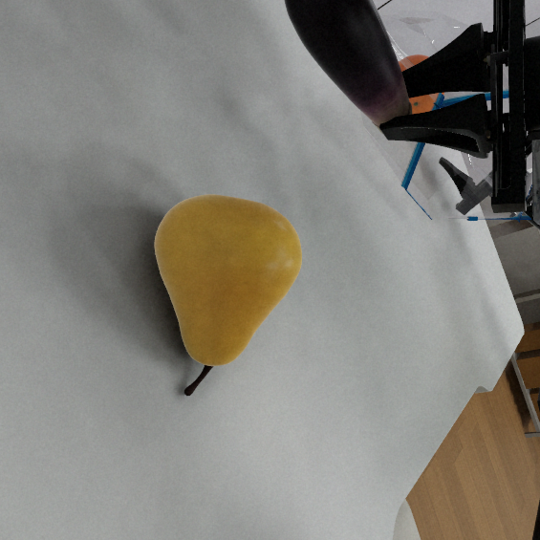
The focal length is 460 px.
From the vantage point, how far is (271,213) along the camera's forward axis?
0.222 m

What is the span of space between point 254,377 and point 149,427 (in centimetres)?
8.1

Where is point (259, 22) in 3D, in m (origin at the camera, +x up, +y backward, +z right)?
(0.233, -0.430, -0.010)

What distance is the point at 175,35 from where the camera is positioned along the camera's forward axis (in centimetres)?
32.2

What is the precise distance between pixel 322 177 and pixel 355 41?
0.181 meters

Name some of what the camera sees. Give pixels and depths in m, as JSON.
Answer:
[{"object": "yellow pear", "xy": [222, 244], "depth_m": 0.204}, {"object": "dark purple eggplant", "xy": [361, 40], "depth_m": 0.262}]

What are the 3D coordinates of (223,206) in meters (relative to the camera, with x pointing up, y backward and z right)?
(0.029, -0.212, -0.022)

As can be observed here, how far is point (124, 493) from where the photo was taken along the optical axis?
0.656 feet

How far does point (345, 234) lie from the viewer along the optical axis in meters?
0.439

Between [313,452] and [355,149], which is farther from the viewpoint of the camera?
[355,149]

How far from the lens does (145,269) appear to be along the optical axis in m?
0.243

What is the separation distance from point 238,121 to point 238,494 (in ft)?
0.836

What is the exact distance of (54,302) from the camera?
200 mm

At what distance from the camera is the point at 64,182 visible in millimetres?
220

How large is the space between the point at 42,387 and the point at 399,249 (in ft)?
1.415

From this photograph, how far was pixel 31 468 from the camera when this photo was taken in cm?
17.5

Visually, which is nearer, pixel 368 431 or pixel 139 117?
pixel 139 117

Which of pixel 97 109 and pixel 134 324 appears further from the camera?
pixel 97 109
